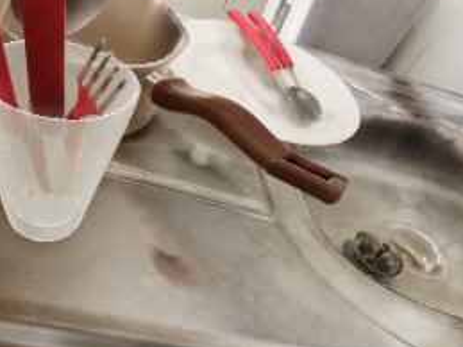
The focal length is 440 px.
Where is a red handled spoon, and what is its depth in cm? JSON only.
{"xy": [308, 110], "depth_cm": 49.3}
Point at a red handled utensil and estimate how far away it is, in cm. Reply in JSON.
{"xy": [43, 77], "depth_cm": 19.6}
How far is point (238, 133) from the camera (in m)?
0.295
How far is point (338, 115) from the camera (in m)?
0.485
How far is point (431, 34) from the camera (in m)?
1.570
